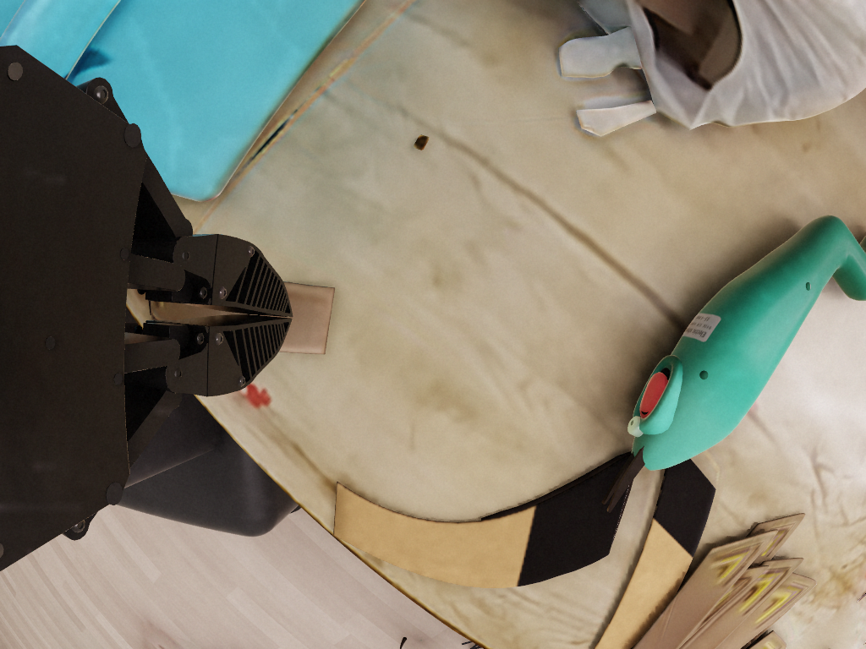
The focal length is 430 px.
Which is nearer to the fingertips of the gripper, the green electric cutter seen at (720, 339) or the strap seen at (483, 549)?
strap
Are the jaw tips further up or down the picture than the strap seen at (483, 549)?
up
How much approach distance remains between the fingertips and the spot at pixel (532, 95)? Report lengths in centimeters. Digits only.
4.6
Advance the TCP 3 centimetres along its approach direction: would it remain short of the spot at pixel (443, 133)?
yes
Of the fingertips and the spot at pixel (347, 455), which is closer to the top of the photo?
the fingertips
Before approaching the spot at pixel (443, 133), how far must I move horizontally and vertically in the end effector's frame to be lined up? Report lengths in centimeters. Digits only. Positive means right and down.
(7.5, -9.9)
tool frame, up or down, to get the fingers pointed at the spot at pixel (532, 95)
up
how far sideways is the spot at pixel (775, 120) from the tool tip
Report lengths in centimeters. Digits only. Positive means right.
26.3
